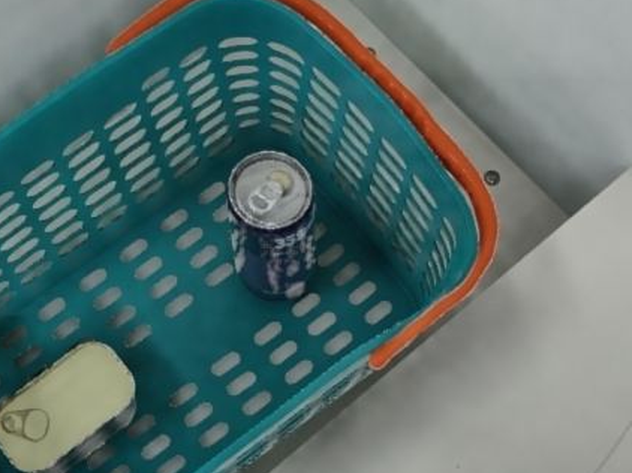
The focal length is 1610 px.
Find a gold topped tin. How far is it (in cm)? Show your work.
Pixel: (69, 413)
Endpoints: (9, 458), (124, 366)
Size in pixels = sqrt((124 - 9)^2 + (458 - 366)^2) = 147 px
Real size: about 10.0 cm
Distance = focal length * real size / size in pixels = 1610 * 10.0 / 147 = 109.5 cm
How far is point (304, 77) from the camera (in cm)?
109.5
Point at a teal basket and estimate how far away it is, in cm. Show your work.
Pixel: (255, 15)
Endpoints: (30, 107), (271, 447)
Size in pixels = sqrt((271 - 30)^2 + (447 - 107)^2) = 417 px
Real size: about 25.9 cm
Distance = focal length * real size / size in pixels = 1610 * 25.9 / 417 = 100.0 cm
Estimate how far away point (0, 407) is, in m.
1.102
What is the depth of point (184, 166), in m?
1.216
